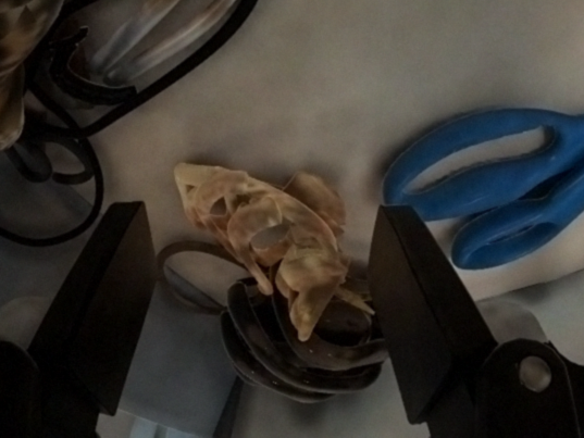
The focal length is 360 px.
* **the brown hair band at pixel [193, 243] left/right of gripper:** left
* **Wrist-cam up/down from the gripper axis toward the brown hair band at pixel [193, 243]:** down
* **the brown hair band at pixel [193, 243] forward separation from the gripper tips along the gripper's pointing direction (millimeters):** 50
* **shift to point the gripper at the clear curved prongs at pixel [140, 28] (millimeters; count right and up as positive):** (-28, +41)
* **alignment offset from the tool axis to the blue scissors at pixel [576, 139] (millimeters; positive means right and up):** (+83, +21)
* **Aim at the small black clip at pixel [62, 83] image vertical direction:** up
